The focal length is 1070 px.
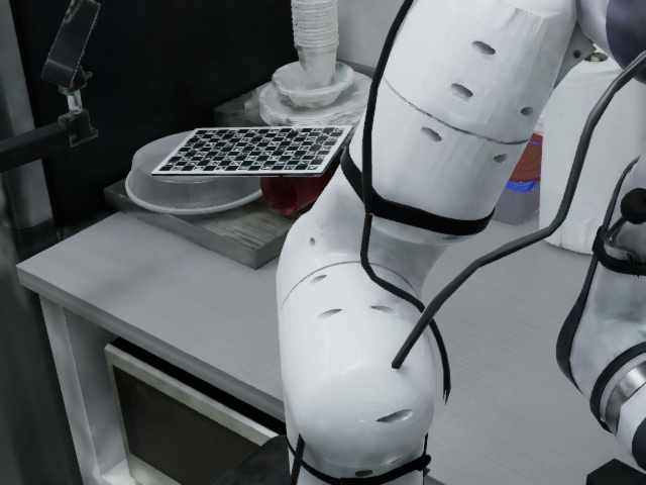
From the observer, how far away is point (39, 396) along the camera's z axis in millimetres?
2004

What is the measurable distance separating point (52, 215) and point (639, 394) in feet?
3.975

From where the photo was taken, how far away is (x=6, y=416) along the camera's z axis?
2132 millimetres

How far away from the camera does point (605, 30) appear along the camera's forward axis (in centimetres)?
65.2

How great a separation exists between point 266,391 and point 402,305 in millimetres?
696

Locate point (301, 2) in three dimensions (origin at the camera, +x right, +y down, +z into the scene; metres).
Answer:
(-0.039, -0.436, 1.944)

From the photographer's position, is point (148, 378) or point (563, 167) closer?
point (563, 167)

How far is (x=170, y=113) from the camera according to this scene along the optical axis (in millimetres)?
1969

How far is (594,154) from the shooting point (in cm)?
158.0

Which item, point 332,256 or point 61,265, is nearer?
point 332,256

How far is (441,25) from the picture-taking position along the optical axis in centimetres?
66.7

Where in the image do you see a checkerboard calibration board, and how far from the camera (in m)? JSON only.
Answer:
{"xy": [283, 144], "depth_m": 1.821}

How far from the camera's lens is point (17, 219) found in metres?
1.790

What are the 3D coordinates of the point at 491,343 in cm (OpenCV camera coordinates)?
(23.3, 13.9, 148.4)

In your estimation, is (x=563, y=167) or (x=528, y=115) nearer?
(x=528, y=115)

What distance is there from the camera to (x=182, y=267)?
1.709m

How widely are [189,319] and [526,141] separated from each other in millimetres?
947

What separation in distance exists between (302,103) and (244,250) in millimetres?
451
